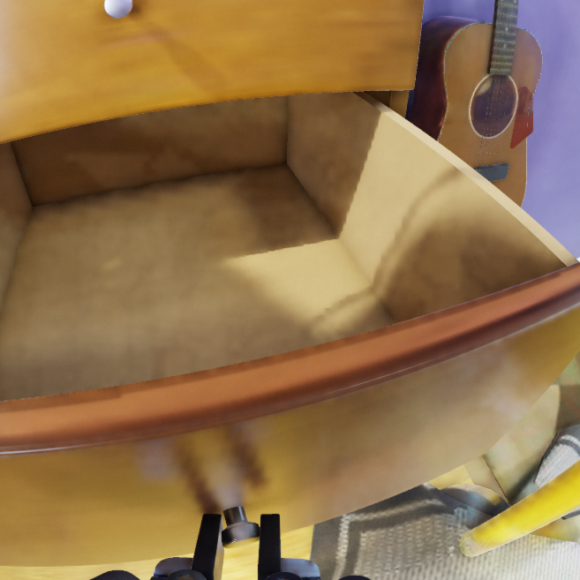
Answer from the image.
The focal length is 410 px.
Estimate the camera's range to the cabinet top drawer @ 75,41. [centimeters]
15.5 cm.
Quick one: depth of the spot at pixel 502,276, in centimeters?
18.1 cm.
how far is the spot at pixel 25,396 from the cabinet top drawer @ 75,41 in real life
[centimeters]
22.9 cm.
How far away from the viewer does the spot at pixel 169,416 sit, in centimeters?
8.5 cm.
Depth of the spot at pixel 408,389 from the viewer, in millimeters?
105 mm.
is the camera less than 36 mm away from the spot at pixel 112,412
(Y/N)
N.
